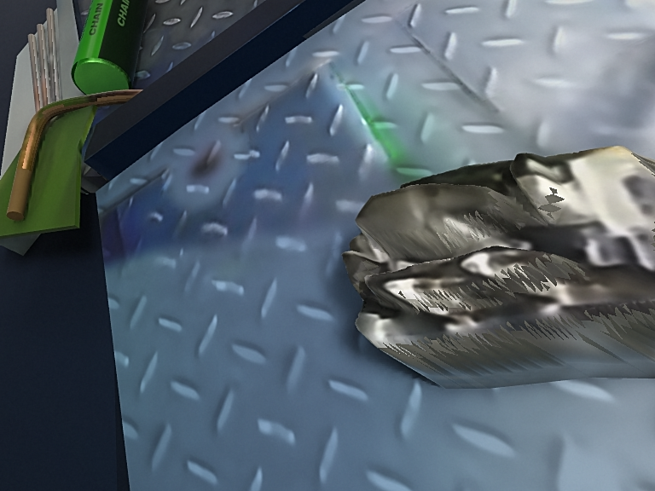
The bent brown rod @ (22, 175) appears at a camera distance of 364 millimeters.
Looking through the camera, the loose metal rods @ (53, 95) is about 468 millimeters away.
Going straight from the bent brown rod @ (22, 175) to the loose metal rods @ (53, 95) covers 146 millimeters.
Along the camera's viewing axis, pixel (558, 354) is 181 millimeters out.
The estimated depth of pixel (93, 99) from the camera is 388 millimeters.
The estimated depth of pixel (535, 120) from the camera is 247 millimeters.
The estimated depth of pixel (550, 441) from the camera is 182 millimeters.
